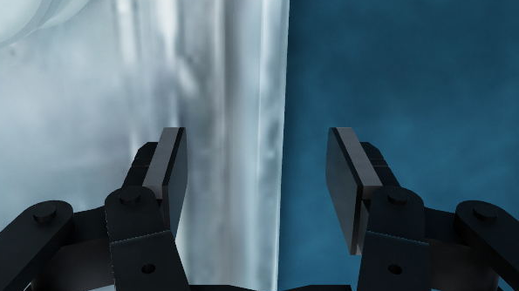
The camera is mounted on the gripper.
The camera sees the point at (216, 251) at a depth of 20.2 centimetres.
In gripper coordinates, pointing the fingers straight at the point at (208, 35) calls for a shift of 1.7 centimetres left and 3.4 centimetres up.
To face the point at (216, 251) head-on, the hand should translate 1.6 centimetres left and 6.2 centimetres down.
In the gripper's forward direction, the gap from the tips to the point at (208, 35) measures 2.9 centimetres.
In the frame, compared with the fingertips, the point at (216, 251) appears lower.
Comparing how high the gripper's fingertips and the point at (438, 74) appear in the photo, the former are lower.
